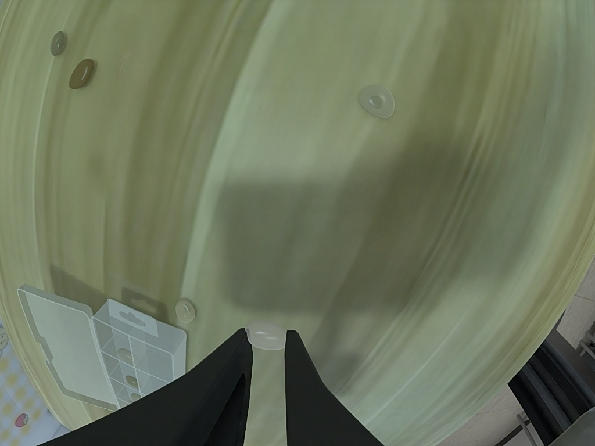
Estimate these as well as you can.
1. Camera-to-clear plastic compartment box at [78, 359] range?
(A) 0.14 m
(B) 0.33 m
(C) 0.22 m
(A)
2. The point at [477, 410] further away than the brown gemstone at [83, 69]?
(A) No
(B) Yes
(B)
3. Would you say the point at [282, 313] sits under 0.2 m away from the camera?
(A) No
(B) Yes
(B)
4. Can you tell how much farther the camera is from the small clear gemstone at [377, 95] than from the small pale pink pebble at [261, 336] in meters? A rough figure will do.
0.02 m
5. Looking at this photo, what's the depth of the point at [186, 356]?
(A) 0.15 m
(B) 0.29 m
(A)
